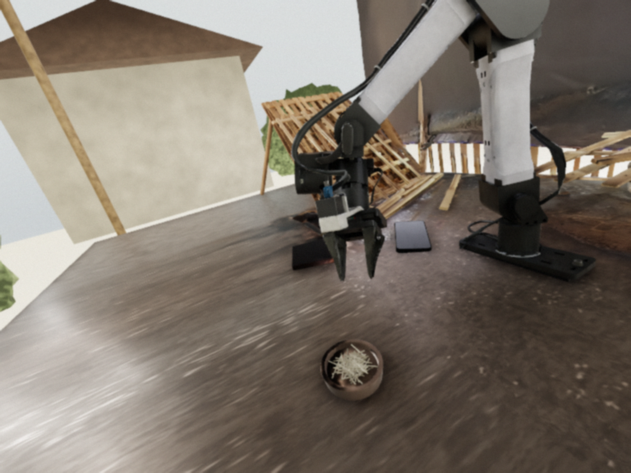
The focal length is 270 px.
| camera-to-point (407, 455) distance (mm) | 249 |
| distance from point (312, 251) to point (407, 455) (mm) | 473 |
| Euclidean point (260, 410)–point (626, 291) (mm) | 529 |
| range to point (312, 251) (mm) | 681 |
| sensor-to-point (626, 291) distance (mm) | 379 |
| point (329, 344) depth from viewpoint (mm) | 396 |
